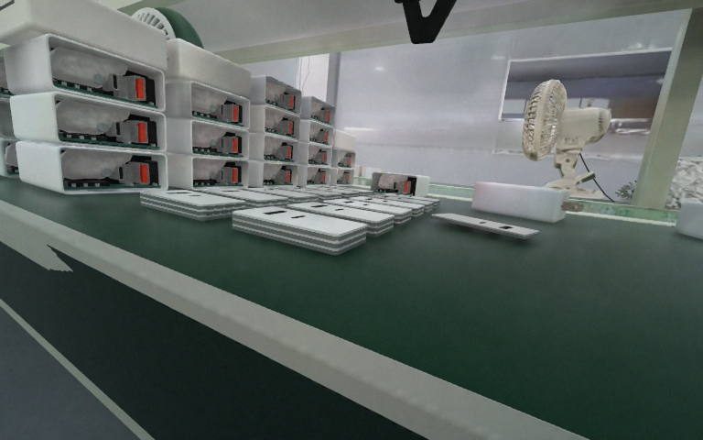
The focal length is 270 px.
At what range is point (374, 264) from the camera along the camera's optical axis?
0.273 ft

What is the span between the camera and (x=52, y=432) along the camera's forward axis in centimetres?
73.9

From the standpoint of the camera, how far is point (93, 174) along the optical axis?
0.519 ft

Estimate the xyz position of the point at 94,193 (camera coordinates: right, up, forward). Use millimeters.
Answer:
(-145, 15, 155)

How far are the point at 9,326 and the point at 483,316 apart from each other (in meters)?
1.848

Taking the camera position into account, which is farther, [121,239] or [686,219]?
[686,219]

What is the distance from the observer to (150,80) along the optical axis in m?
0.175

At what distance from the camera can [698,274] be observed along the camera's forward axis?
0.344ft

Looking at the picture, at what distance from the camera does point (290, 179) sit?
0.310 metres

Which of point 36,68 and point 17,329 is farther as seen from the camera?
point 17,329

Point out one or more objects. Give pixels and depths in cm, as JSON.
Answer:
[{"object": "white faceplate", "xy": [467, 221], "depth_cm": 15.0}, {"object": "white charger", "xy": [553, 211], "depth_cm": 20.4}, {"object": "white clip fan", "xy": [576, 127], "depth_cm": 73.0}]

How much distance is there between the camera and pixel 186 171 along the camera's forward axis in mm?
205

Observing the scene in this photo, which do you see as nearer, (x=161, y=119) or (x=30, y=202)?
(x=30, y=202)

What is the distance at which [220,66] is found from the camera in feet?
0.697

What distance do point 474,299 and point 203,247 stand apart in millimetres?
78

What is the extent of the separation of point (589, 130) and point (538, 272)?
2.867 ft

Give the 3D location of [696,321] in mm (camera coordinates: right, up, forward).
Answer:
(81, -24, 64)

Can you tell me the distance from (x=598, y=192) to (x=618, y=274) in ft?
2.740
